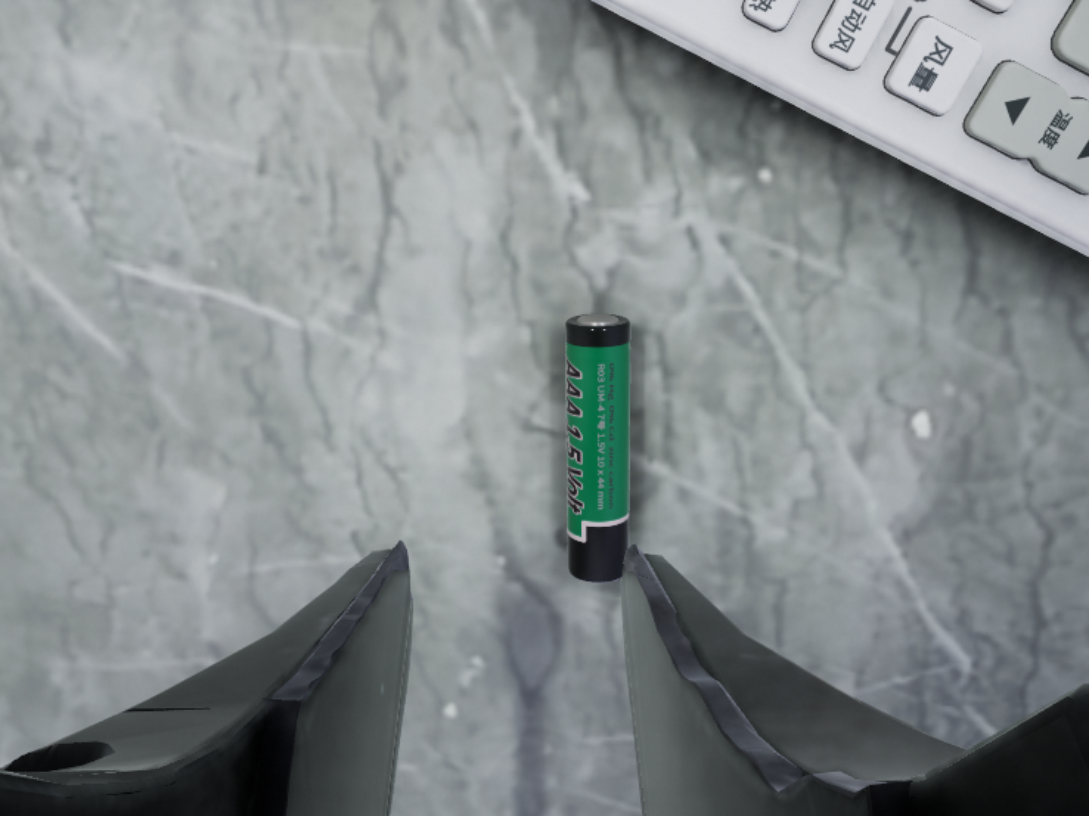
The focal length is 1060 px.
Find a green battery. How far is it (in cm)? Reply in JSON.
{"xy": [601, 505], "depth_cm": 16.9}
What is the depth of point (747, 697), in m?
0.09
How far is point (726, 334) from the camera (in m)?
0.17
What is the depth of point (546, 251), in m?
0.17
